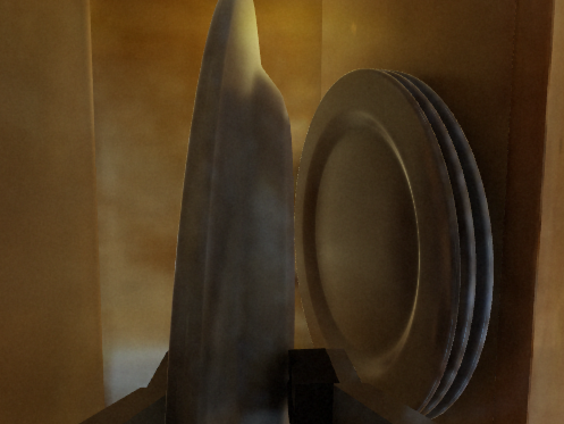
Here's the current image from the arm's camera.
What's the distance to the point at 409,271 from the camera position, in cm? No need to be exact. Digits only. 20
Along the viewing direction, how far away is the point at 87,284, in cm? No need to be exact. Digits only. 35
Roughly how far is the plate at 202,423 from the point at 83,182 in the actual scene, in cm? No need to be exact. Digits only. 36
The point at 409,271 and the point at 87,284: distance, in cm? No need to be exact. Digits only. 34
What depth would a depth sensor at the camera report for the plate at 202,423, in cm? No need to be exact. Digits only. 5
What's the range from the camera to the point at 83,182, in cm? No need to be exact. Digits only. 34
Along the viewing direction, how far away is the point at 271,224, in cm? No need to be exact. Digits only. 8
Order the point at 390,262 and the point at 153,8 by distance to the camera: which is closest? point at 390,262
